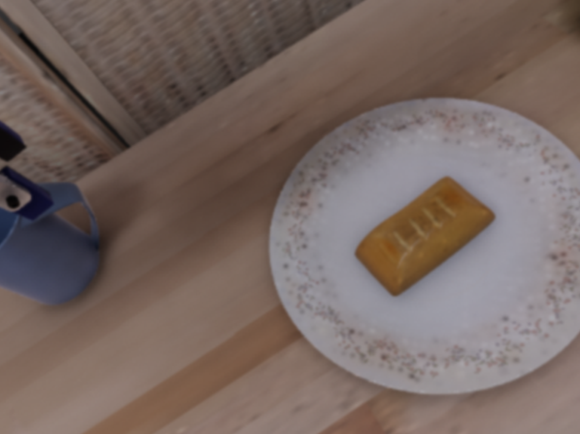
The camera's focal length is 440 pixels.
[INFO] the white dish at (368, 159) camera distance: 0.400 m.
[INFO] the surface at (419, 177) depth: 0.382 m.
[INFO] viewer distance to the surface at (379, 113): 0.408 m.
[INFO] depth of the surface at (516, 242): 0.331 m.
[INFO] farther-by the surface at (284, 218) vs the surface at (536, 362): 0.108 m.
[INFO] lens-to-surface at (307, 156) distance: 0.407 m.
